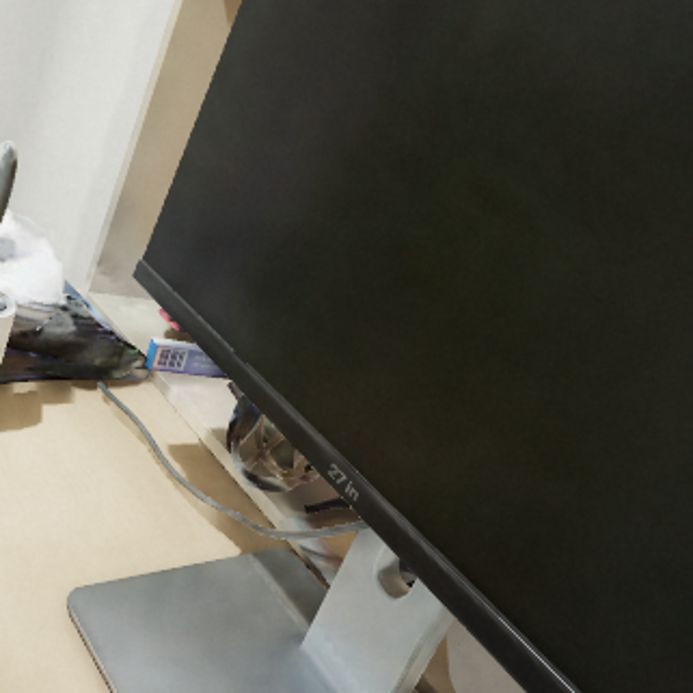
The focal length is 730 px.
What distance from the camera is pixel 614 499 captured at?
29.7 centimetres

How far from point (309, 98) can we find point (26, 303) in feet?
1.171

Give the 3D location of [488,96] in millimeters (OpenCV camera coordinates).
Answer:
(65, -119, 352)

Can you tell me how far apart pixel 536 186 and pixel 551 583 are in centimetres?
16.4

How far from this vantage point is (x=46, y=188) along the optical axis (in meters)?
1.588

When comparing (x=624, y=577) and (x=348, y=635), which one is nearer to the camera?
(x=624, y=577)

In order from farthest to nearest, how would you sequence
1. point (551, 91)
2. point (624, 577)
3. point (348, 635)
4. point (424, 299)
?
point (348, 635)
point (424, 299)
point (551, 91)
point (624, 577)

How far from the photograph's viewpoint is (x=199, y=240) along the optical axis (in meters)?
0.500

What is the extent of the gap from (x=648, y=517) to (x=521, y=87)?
0.188m

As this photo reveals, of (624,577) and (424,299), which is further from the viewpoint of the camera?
(424,299)

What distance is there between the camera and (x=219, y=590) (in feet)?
1.721

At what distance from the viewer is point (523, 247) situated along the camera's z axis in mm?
332

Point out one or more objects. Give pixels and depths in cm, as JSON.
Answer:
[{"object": "cables", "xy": [238, 432], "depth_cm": 68.0}]

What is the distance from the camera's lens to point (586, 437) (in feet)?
1.005

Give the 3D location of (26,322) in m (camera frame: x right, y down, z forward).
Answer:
(-0.301, -0.023, 0.652)

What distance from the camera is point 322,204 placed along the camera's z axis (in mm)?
420

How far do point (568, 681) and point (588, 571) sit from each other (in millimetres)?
42

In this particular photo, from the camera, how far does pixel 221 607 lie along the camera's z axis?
0.510 m
